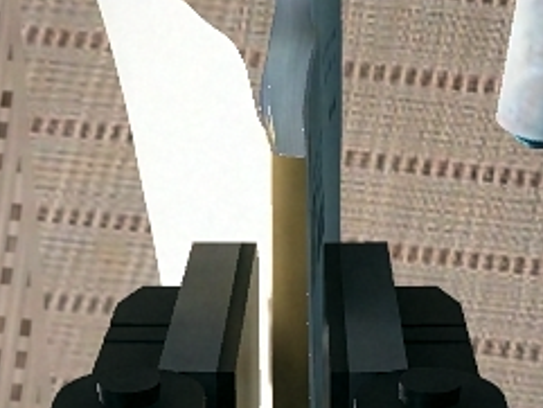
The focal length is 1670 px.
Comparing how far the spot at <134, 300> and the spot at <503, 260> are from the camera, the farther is the spot at <503, 260>.
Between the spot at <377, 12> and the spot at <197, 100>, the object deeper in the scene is the spot at <377, 12>.
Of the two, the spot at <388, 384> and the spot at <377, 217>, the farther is the spot at <377, 217>.
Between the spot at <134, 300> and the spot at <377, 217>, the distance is 92cm.
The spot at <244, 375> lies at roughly 15cm from the camera.
